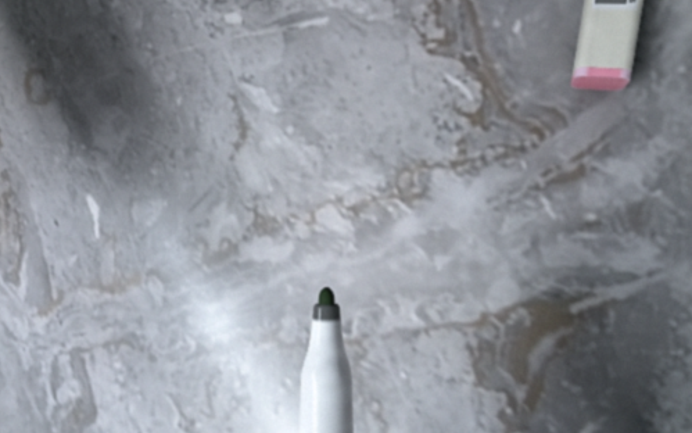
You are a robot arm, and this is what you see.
Prompt: From this vantage point, how far off is the spot at pixel column 108, row 85 in centimeters? Format: JSON
Response: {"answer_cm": 17.6}

Prompt: Which object, the spot at pixel column 655, row 2 or the spot at pixel column 211, row 387, has more distance to the camera? Format: JSON
Response: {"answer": "spot at pixel column 211, row 387"}

Prompt: What's the range from the camera to the spot at pixel column 433, row 272 in centimeters? Format: JSON
Response: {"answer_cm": 14.4}

Prompt: what is distance of the spot at pixel column 315, row 132 to the camera
Give it in centimeters. Format: JSON
Response: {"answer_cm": 15.5}

Prompt: distance the spot at pixel column 433, row 272 and the spot at pixel column 444, row 197
Give it in centimeters. Format: JSON
Response: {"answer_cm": 2.0}

Prompt: At what distance from the camera does the spot at pixel column 444, row 197 appear in centimeters? Format: JSON
Response: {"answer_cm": 14.3}

